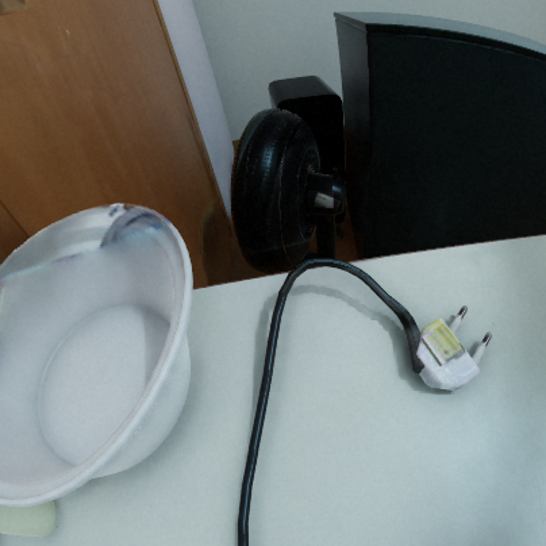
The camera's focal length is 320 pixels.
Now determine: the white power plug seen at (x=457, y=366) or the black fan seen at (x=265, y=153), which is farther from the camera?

The black fan.

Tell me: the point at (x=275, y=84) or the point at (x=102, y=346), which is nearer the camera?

The point at (x=102, y=346).

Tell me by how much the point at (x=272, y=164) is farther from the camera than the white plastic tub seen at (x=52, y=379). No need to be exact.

48 cm.

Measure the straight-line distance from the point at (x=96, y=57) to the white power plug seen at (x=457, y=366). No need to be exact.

60 cm.

